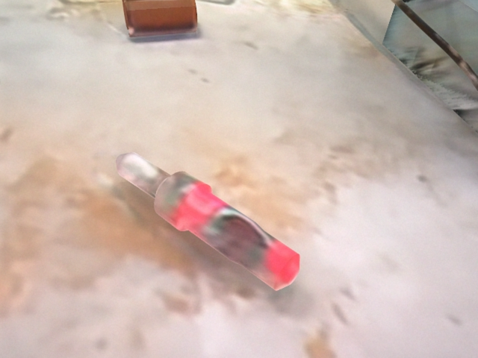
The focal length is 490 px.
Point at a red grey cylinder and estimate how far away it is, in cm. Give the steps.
Position in the image: (240, 234)
Endpoints: (195, 234), (219, 198)
Size in the image = sqrt((219 - 195)^2 + (234 - 198)^2) = 43 px
True size ≈ 3.8 cm
Distance = focal length * true size / size in the image = 490 * 3.8 / 43 = 43.3 cm
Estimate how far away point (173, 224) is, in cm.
43.2
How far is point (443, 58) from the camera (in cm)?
64.2
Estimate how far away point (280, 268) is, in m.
0.380
